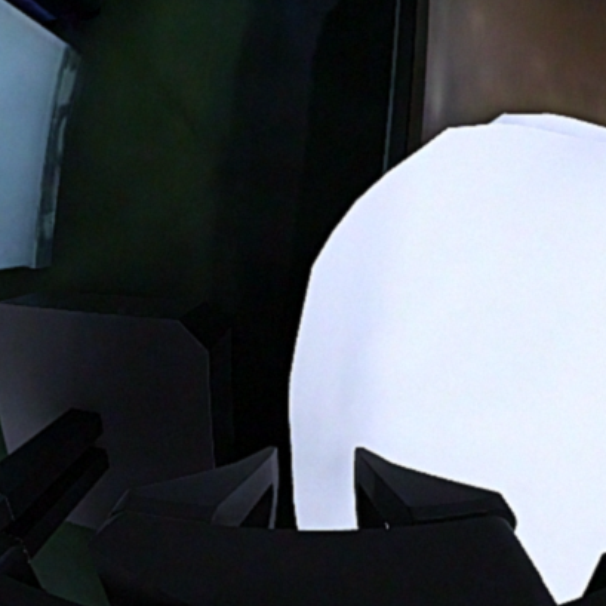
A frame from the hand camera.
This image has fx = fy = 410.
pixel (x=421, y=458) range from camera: 15.6 cm.
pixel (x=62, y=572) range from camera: 127.1 cm.
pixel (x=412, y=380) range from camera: 15.0 cm.
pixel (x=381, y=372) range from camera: 14.9 cm.
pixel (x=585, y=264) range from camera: 13.9 cm.
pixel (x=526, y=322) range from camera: 14.4 cm.
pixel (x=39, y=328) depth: 80.5 cm.
